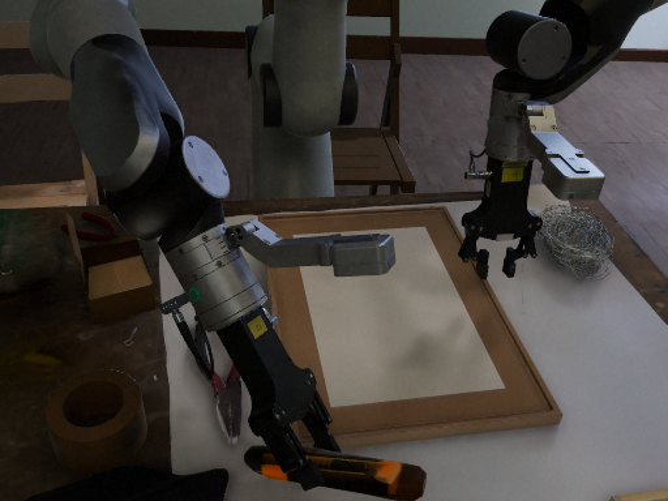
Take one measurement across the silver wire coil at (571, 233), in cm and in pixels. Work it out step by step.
Actual size ≈ 11.3 cm
Opposite edges: (545, 207), (602, 264)
Size in the image = √((602 − 545)² + (264 − 207)²) = 81 px
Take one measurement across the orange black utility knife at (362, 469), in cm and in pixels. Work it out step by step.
Actual size ≈ 3.0 cm
Opposite edges: (359, 492), (365, 456)
Size in the image = √((365 − 359)² + (492 − 456)²) = 36 px
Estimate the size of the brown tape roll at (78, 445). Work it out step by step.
Actual size ≈ 9.4 cm
Opposite edges: (82, 373), (112, 468)
Size in the image = √((112 − 82)² + (468 − 373)²) = 100 px
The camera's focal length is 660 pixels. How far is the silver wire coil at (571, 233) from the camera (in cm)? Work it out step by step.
Depth = focal length × actual size / size in the image = 660 × 11.3 / 81 = 92.1 cm
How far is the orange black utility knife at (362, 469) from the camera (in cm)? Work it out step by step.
Depth = focal length × actual size / size in the image = 660 × 3.0 / 36 = 55.0 cm
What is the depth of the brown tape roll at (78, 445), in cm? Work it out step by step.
Depth = focal length × actual size / size in the image = 660 × 9.4 / 100 = 62.0 cm
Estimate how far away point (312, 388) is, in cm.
58.1
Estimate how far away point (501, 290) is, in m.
0.84
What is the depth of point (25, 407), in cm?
65.5
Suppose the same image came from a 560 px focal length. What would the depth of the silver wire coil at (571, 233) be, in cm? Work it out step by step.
Depth = focal length × actual size / size in the image = 560 × 11.3 / 81 = 78.1 cm
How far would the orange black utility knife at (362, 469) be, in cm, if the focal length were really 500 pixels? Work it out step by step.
Depth = focal length × actual size / size in the image = 500 × 3.0 / 36 = 41.7 cm
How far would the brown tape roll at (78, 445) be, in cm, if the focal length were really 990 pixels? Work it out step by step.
Depth = focal length × actual size / size in the image = 990 × 9.4 / 100 = 93.1 cm
